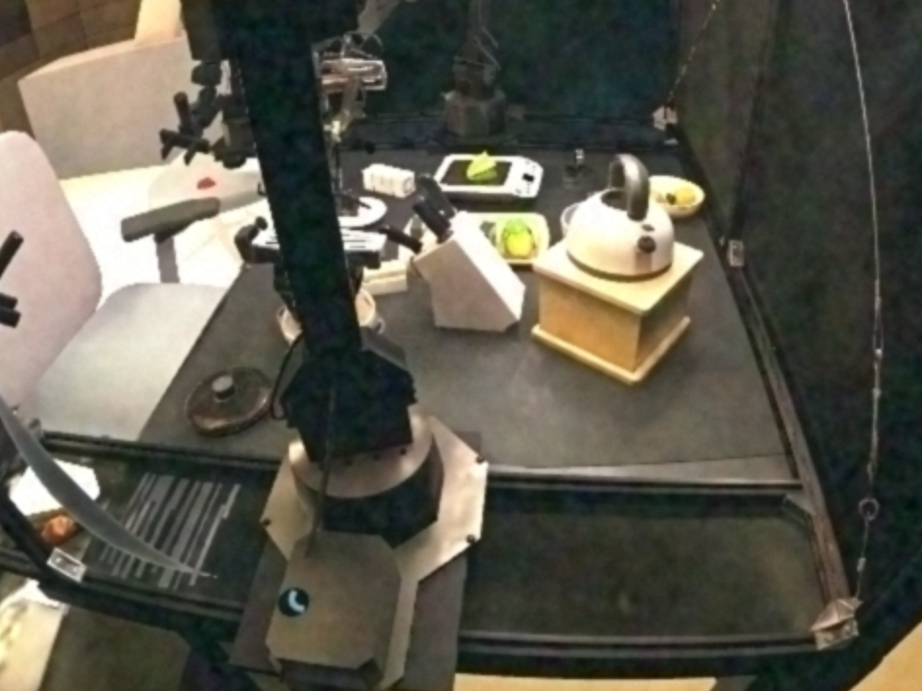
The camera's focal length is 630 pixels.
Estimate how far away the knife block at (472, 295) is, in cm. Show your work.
Physical size: about 15.4 cm
Opposite edges: (425, 232), (499, 331)
Apparent size = sqrt((499 - 425)^2 + (331 - 232)^2) = 124 px
Distance = focal length * physical size / apparent size = 630 * 15.4 / 124 = 78.2 cm
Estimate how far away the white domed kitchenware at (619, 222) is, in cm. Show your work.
Physical size: about 11.9 cm
Opposite edges: (586, 199), (673, 260)
Apparent size = sqrt((673 - 586)^2 + (260 - 199)^2) = 106 px
Distance = focal length * physical size / apparent size = 630 * 11.9 / 106 = 70.7 cm
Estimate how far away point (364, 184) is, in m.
1.14
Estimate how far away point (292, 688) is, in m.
0.43
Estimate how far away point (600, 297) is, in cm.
66.9
